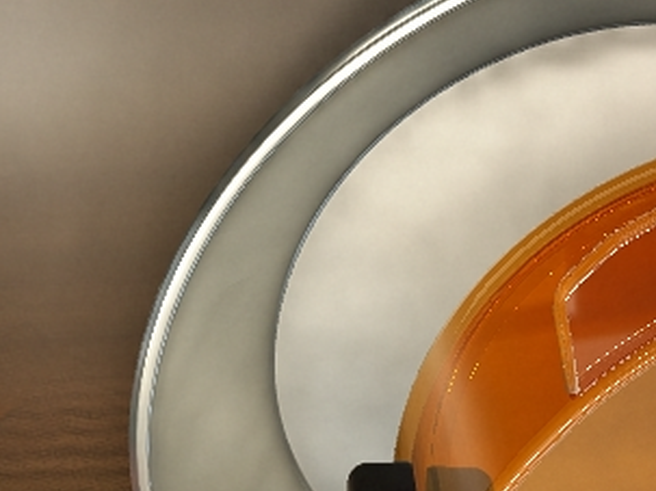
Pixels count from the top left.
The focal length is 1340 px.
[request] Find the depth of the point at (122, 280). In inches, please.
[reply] 7.2
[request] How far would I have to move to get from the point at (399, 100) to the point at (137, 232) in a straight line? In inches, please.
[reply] 1.6
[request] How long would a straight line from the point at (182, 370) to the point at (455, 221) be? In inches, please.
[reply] 1.7
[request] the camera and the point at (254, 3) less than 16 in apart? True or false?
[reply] True
